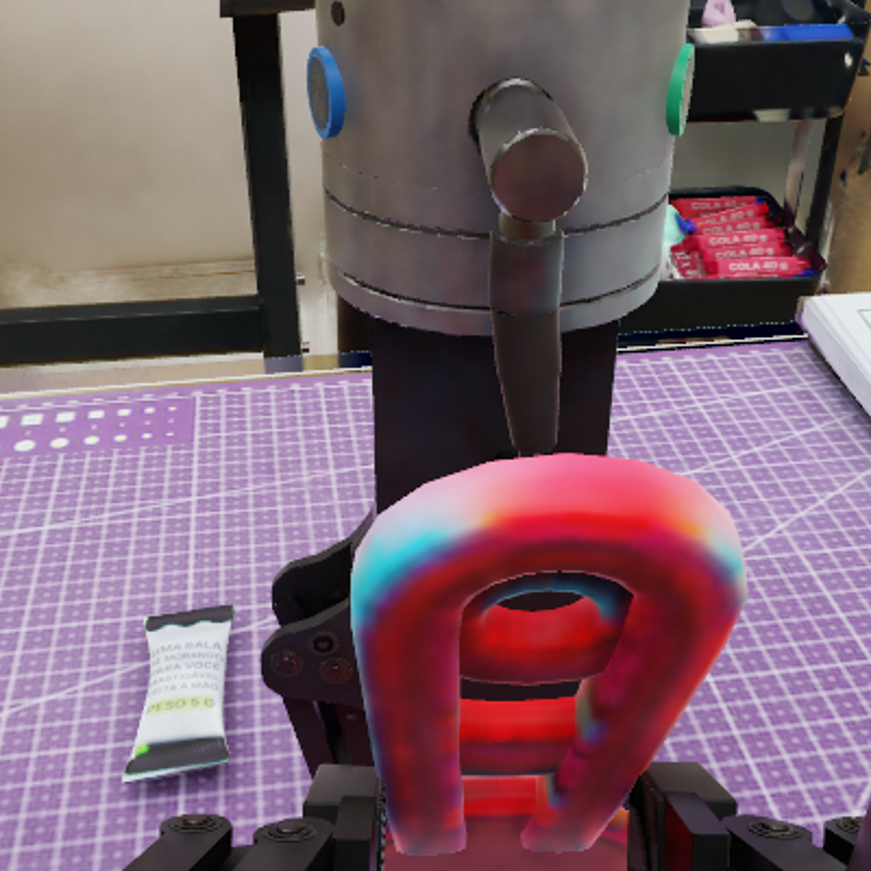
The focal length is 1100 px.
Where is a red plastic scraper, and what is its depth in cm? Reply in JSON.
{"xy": [406, 602], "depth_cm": 9.9}
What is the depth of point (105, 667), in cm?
32.2
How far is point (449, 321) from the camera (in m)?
0.167
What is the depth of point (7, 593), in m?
0.349
